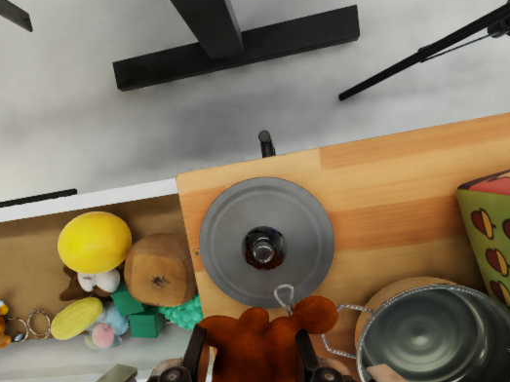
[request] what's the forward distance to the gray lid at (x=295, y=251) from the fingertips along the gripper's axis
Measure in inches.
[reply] Around 2.0 inches to go.
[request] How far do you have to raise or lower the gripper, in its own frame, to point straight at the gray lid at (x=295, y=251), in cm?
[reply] The up/down move of the end effector in its own frame that lines it up with the gray lid at (x=295, y=251) is 3.2 centimeters up.
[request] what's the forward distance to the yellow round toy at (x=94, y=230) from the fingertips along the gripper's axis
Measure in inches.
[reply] Around 4.8 inches to go.
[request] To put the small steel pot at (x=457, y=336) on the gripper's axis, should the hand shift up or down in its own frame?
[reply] In gripper coordinates, the vertical direction toward the small steel pot at (x=457, y=336) is down.
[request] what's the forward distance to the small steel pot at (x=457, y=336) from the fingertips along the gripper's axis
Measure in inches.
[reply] Around 1.8 inches to go.
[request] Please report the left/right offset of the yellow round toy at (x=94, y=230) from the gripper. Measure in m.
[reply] Roughly 0.145 meters to the left for the yellow round toy at (x=94, y=230).
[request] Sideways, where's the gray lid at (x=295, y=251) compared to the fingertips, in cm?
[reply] My estimate is 3.2 centimeters to the right.
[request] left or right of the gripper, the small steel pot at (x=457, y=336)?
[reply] I'm going with right.
